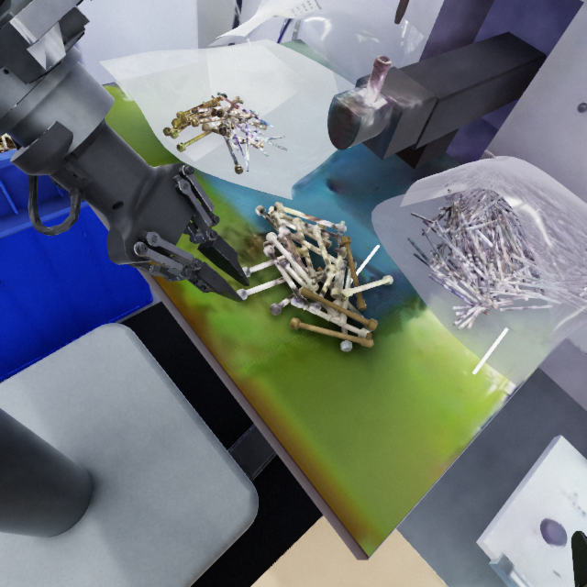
Depth reading at pixel column 9, row 300? Roughly is fine.
94 cm
What distance separates pixel column 89, row 105 from the brown knobbed rod at column 293, row 323? Roughly is fine.
25 cm
the depth at the brown knobbed rod at column 293, row 323? Roughly is fine.
41 cm
please estimate depth for pixel column 135, row 116
Roughly is fine.
55 cm
Estimate depth: pixel column 384, row 131. Roughly is fine.
46 cm
i need the depth for pixel column 89, row 105
Roughly is fine.
24 cm
Guess how far pixel column 185, row 218 is from the lens. Roughly is fine.
32 cm
